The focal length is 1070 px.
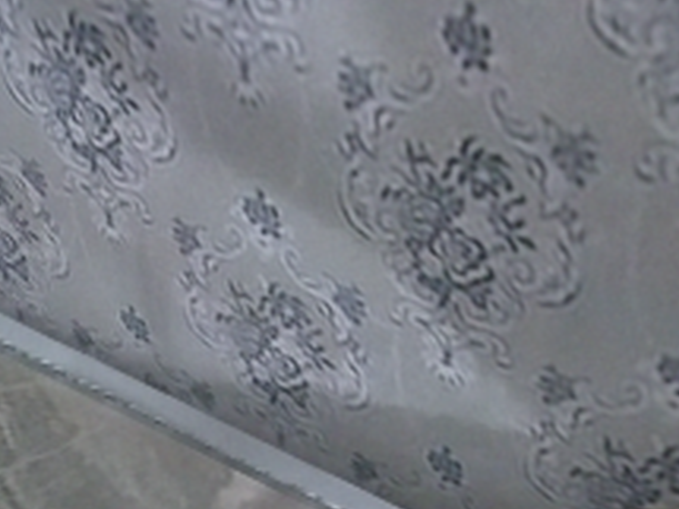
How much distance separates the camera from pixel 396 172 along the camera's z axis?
250 millimetres

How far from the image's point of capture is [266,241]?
0.951 feet

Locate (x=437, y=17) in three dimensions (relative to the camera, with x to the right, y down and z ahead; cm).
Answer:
(2.0, -4.7, 22.1)

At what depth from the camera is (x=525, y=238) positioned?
238 mm

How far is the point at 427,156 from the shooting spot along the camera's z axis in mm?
242

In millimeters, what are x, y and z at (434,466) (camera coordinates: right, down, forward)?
(27, 60, 301)

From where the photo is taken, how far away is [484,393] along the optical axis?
272 mm

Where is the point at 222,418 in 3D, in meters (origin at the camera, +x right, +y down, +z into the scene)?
(-0.038, 0.054, 0.351)

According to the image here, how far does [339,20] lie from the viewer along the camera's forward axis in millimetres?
236

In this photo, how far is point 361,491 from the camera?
0.318m

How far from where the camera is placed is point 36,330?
0.391 metres

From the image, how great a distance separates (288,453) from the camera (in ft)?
1.115
